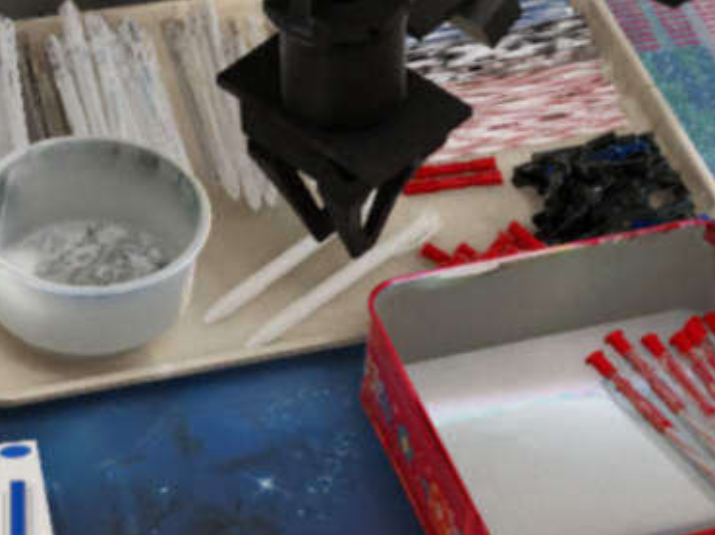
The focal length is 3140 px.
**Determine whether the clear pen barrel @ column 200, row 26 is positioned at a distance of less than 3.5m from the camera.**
yes

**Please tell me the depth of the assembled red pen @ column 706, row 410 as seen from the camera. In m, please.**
1.48

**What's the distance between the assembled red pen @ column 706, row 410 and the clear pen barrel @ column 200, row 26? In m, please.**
0.35

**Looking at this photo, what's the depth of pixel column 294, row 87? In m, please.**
1.42

